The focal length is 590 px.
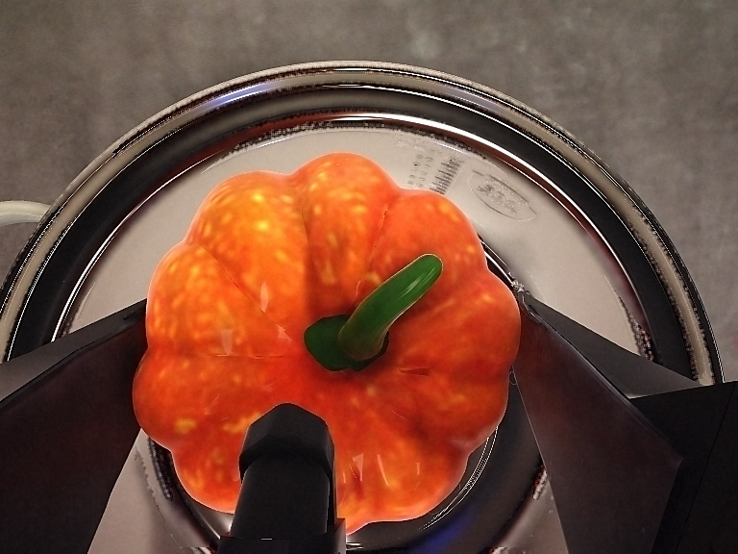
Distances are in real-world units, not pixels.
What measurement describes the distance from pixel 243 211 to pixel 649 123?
0.297 m

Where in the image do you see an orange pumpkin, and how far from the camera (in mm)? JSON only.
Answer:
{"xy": [267, 285], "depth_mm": 104}

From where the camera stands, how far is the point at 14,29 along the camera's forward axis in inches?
13.12

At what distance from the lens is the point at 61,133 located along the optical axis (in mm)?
328

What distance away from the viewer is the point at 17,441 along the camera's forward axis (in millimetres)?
88

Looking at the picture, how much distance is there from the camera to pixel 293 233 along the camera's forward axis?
10.6 cm

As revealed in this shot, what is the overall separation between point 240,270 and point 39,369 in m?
0.036

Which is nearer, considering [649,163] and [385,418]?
[385,418]

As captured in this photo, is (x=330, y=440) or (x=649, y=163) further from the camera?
(x=649, y=163)

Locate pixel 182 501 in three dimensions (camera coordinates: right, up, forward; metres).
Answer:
(-0.084, -0.101, 0.264)

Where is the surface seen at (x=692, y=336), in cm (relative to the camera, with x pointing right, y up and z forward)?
(10.5, -1.9, 19.0)

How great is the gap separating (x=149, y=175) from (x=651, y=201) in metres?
0.264

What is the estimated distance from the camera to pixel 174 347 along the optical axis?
108 millimetres

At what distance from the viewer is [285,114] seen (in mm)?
200

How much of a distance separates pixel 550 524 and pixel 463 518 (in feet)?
0.126

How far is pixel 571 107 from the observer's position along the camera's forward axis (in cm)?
33.1

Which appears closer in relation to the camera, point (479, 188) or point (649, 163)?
point (479, 188)

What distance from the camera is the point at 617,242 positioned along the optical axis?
0.196 m
